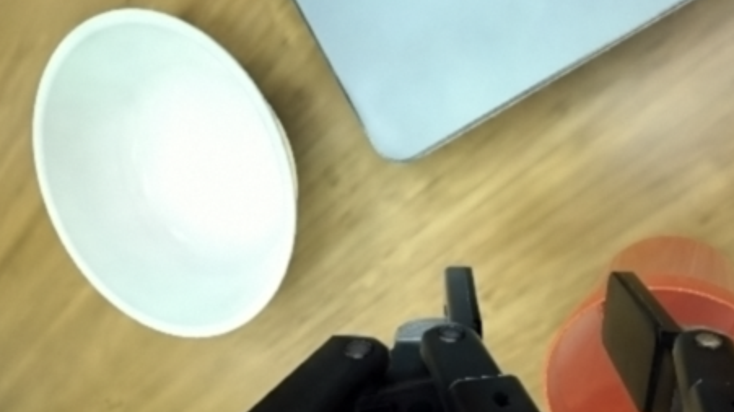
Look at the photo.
left/right distance from the fingertips to the white bowl @ <197, 158>
(A) left by 15.7 cm
(B) right by 15.7 cm
A

Based on this wrist cam shot, is the spot at pixel <235, 323> left of where the TCP is now?
(A) Yes
(B) No
A

Find how much the spot at pixel <235, 323> is above or below the end effector axis, per the wrist camera.
(A) down by 6.7 cm
(B) up by 6.7 cm
A

What distance along the pointing axis separates the jaws from the white bowl @ <197, 158>?
(A) 17.3 cm
(B) 11.3 cm
A

How far forward until the jaws are level with the spot at pixel <235, 323>?
(A) 11.1 cm
(B) 6.3 cm
A

